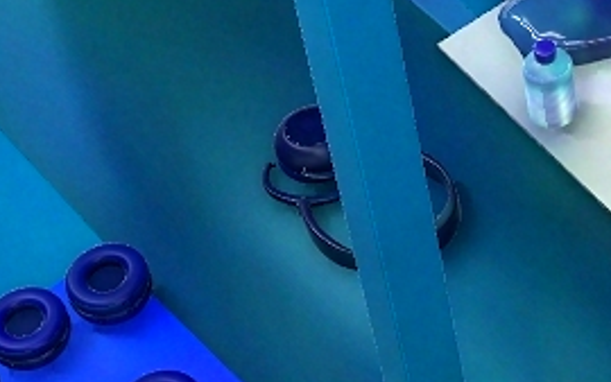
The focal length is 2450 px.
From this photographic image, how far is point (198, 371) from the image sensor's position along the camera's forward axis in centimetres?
224.9

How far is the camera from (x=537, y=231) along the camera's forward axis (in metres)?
2.299

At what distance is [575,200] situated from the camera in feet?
7.596

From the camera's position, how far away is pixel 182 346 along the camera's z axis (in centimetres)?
227.1

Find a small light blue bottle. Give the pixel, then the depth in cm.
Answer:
(548,75), 231.2 cm

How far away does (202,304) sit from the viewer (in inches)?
91.09

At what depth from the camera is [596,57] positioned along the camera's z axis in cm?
239.4

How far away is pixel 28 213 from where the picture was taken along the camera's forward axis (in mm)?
2420

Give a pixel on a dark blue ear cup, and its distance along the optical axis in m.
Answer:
(21, 313), 2.290 m

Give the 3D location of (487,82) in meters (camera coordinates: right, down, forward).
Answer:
(0.180, -0.107, 2.418)

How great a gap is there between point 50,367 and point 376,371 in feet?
1.007

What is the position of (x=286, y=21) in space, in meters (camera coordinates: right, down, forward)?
(-0.020, -0.175, 2.539)

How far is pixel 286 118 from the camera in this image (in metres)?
2.392

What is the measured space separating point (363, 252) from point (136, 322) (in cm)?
80.0
